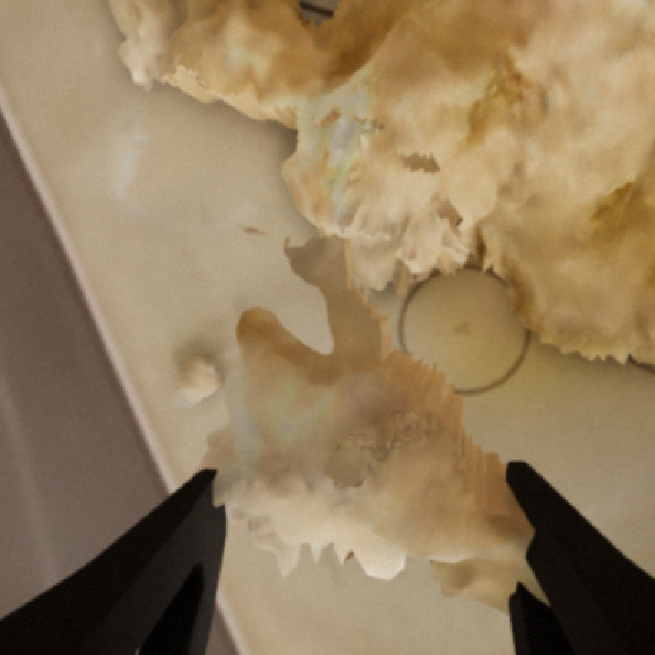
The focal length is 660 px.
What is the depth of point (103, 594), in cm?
7.2
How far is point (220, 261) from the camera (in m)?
0.24
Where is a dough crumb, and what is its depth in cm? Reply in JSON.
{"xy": [192, 386], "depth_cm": 24.0}
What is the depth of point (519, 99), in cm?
17.9
